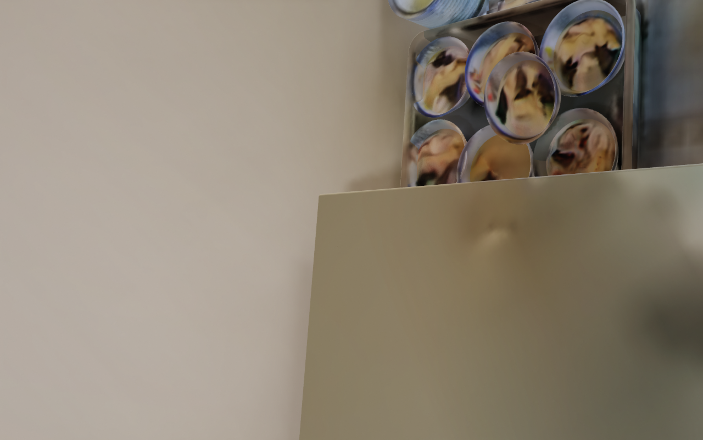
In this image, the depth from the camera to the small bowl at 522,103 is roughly 1.24 m.
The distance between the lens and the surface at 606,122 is 1.18 m.
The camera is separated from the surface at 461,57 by 1.38 m.
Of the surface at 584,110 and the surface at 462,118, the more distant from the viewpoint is the surface at 462,118.
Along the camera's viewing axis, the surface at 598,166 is 1.18 m out.
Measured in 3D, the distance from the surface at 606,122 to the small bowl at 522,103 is 0.12 m.
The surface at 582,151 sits 1.21 m from the camera.
